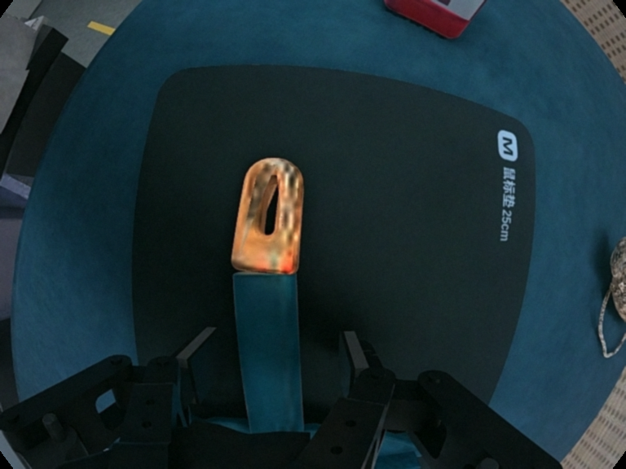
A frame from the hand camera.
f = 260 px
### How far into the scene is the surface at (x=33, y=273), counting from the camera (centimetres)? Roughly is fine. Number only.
13

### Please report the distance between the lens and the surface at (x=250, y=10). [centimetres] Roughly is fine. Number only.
13

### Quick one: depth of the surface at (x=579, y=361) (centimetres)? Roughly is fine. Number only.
13

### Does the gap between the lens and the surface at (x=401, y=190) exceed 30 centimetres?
nope

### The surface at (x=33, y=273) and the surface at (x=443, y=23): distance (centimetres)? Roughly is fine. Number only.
37

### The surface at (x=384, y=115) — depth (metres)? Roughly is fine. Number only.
0.13

